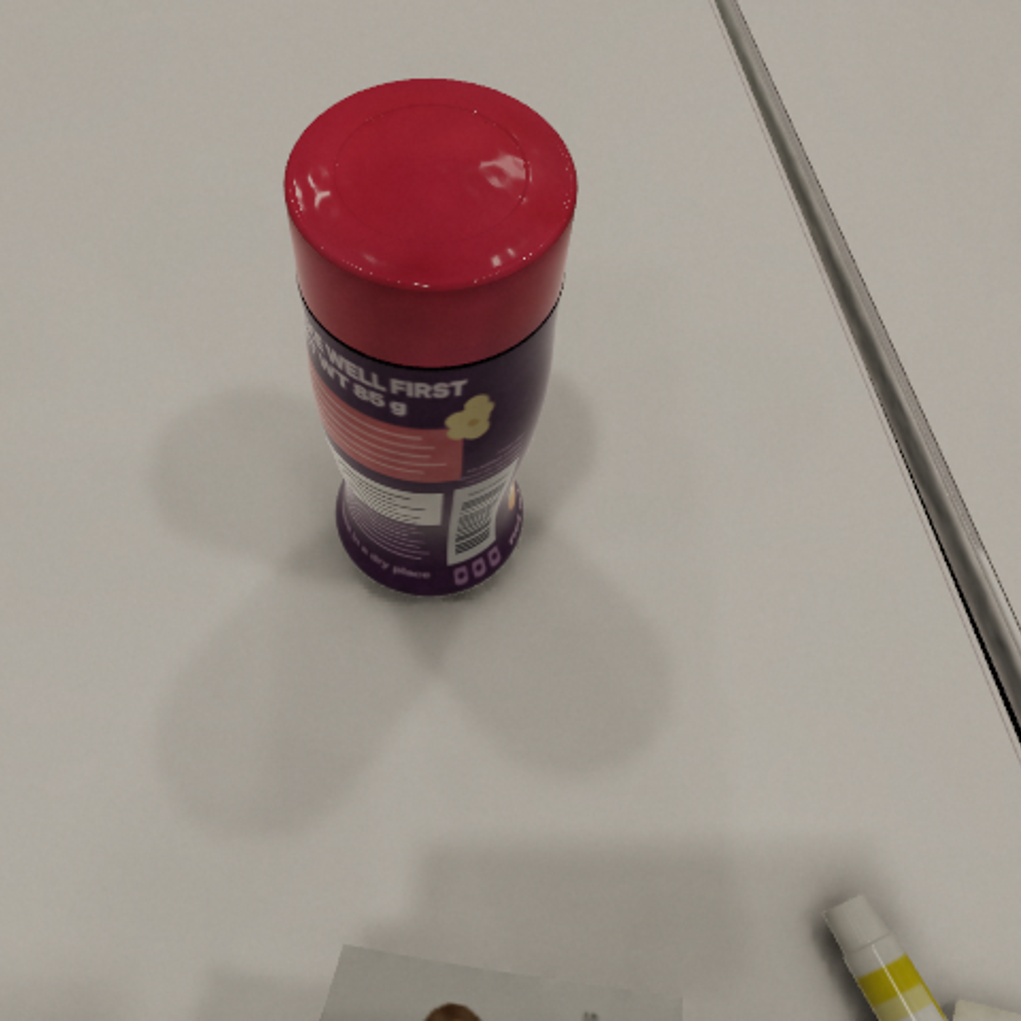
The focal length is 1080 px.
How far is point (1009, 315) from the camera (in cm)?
32.3
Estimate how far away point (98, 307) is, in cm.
31.8
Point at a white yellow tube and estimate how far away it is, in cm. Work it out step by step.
Position in the image: (875, 962)
Endpoints: (857, 984), (905, 954)
Size in pixels = √((905 − 857)² + (984 − 954)²) = 57 px
True size ≈ 1.2 cm
Depth = focal length × true size / size in pixels = 1080 × 1.2 / 57 = 22.7 cm
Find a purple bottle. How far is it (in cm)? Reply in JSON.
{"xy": [405, 530], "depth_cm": 24.6}
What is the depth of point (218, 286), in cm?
32.3
